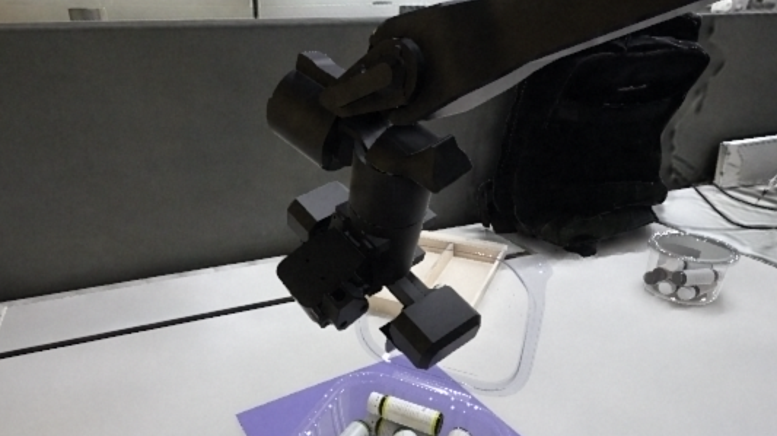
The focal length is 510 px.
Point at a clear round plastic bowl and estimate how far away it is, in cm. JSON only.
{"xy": [668, 274], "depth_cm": 78.7}
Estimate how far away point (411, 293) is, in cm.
38.9
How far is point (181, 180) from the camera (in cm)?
84.3
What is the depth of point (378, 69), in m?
0.271
